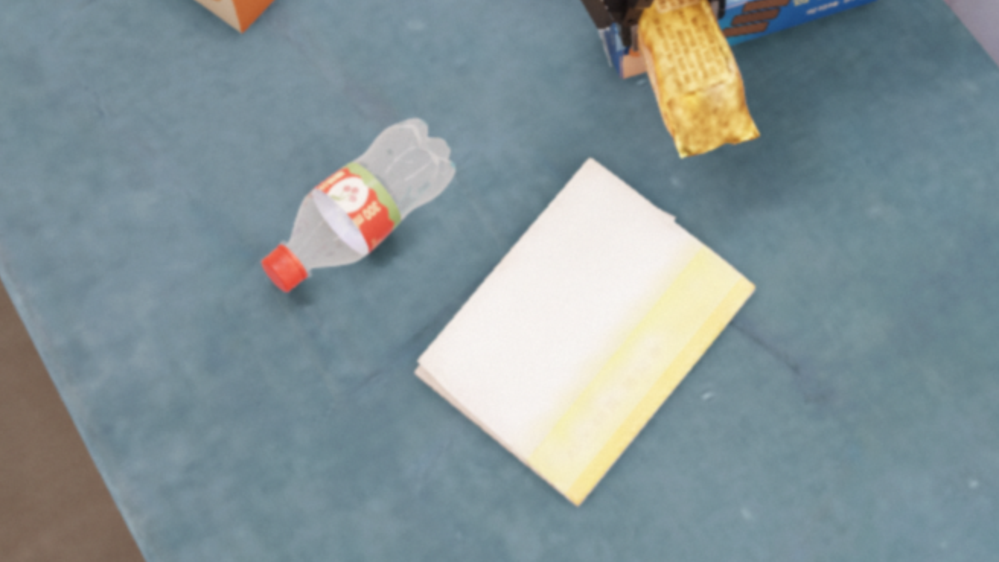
The longest side of the clear plastic bottle seen at (320, 233) is approximately 0.13 m.
The clear plastic bottle seen at (320, 233) measures 0.06 m across.
